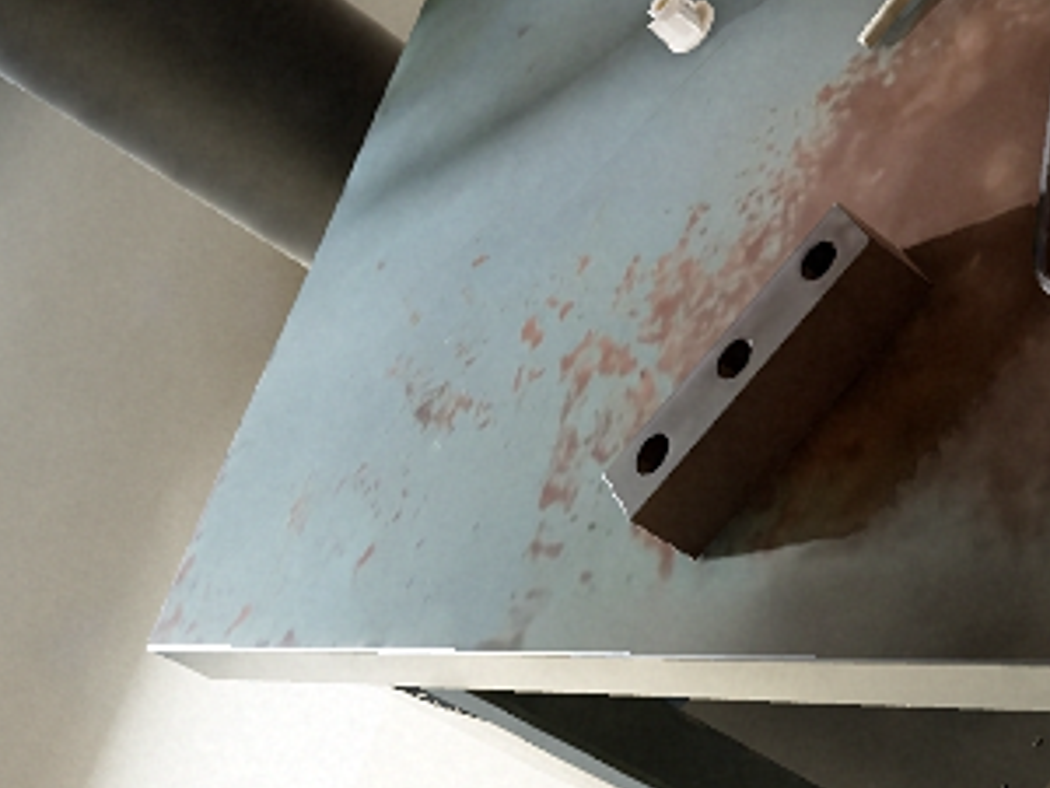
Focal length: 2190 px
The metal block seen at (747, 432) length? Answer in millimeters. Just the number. 121
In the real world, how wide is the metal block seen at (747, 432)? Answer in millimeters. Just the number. 40
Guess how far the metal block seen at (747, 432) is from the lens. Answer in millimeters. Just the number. 695
